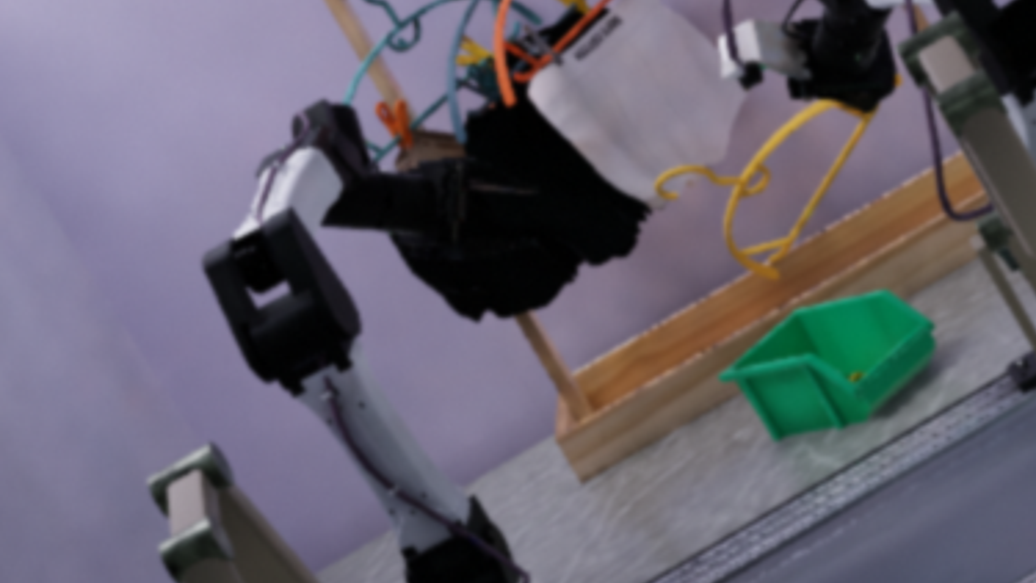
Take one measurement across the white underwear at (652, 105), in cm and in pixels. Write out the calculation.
Physical size ~ 20.3 cm
Opposite edges: (583, 36), (712, 165)
Apparent size = sqrt((712 - 583)**2 + (165 - 36)**2) = 182 px
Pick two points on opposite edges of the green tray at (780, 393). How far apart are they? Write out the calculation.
Physical size ~ 18.2 cm
Opposite edges: (765, 422), (905, 301)
Apparent size = sqrt((905 - 765)**2 + (422 - 301)**2) = 185 px
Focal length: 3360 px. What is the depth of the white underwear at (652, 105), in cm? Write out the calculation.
Depth = focal length * physical size / apparent size = 3360 * 20.3 / 182 = 374.8 cm
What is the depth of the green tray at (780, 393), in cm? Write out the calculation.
Depth = focal length * physical size / apparent size = 3360 * 18.2 / 185 = 330.6 cm
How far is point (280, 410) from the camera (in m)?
3.72
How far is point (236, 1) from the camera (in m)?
3.70
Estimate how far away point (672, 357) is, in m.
3.69
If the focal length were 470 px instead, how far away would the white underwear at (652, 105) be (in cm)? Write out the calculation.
Depth = focal length * physical size / apparent size = 470 * 20.3 / 182 = 52.4 cm
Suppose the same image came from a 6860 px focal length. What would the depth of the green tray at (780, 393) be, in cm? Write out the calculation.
Depth = focal length * physical size / apparent size = 6860 * 18.2 / 185 = 674.9 cm
